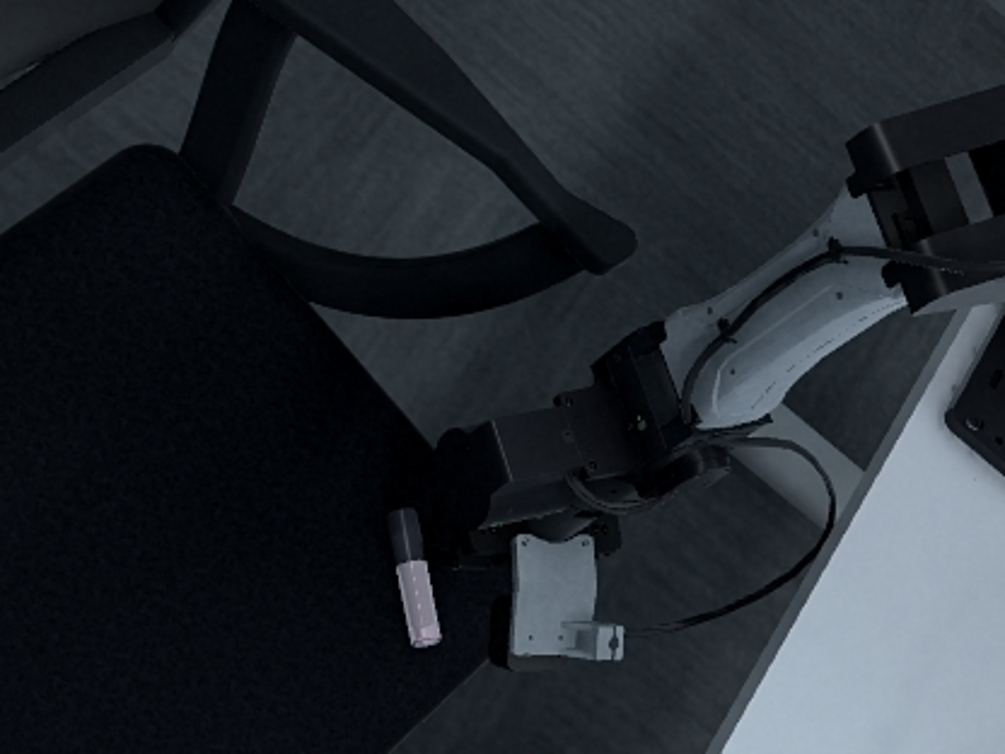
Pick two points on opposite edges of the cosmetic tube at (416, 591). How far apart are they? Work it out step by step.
True span ~ 5.6 cm
Endpoints: (410, 561), (427, 646)
Span in the image = sqrt((427 - 410)**2 + (646 - 561)**2) = 87 px
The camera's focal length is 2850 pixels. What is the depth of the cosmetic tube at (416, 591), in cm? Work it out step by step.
Depth = focal length * true span / span in the image = 2850 * 5.6 / 87 = 183.4 cm
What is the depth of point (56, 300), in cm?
177.8
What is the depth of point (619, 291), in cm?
260.3
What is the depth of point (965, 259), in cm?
132.9
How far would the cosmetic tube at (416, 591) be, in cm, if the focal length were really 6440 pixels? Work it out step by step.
Depth = focal length * true span / span in the image = 6440 * 5.6 / 87 = 414.5 cm
